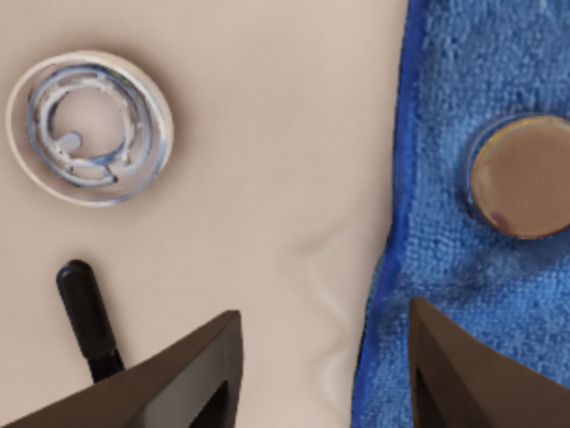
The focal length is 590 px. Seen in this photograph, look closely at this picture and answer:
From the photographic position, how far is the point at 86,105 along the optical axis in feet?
0.614

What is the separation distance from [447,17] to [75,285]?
15.0 cm

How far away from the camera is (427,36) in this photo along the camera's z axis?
0.541 ft

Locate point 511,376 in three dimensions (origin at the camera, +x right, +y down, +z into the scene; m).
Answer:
(0.029, 0.020, 0.074)

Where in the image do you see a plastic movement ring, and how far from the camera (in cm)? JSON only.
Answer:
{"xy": [75, 139], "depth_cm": 18.9}

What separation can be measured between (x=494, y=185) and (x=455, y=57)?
0.042 m

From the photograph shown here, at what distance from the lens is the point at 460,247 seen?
189mm

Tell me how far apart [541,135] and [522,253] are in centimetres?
4.2

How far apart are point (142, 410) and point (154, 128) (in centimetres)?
12.4

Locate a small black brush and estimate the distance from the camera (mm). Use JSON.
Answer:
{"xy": [75, 288], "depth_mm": 215}

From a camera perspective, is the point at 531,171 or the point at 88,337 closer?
the point at 531,171

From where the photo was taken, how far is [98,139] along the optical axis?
0.629 ft

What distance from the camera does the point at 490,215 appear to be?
0.598ft

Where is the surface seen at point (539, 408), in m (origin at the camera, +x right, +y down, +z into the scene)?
(0.028, 0.021, 0.064)

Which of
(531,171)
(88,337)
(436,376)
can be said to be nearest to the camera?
(436,376)

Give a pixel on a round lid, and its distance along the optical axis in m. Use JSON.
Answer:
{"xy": [40, 171], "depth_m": 0.194}

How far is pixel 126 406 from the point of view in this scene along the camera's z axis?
0.078m

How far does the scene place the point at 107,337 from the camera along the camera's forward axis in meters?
0.222

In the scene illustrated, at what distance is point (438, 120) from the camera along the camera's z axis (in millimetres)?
176
